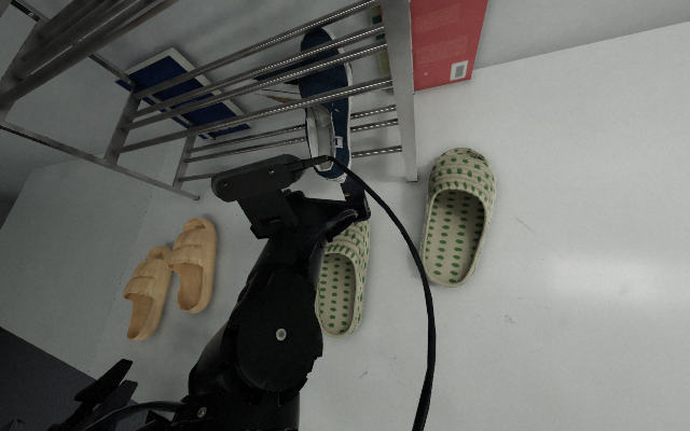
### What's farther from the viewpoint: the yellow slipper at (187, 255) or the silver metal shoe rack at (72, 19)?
the yellow slipper

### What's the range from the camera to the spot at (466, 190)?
306 mm

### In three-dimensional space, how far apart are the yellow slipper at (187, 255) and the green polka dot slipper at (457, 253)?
593 mm

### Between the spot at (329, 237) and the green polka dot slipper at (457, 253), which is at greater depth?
the green polka dot slipper at (457, 253)

